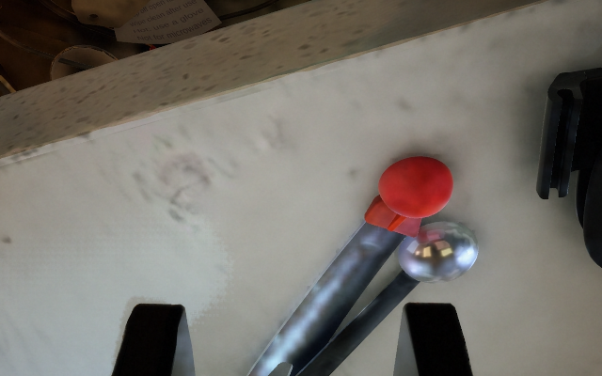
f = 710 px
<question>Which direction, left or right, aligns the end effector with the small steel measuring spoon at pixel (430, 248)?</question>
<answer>right</answer>
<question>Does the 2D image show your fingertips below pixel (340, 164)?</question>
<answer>yes</answer>
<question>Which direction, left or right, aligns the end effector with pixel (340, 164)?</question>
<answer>right</answer>
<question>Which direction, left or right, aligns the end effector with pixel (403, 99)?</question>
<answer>right</answer>
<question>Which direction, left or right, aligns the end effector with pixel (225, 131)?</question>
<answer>left</answer>
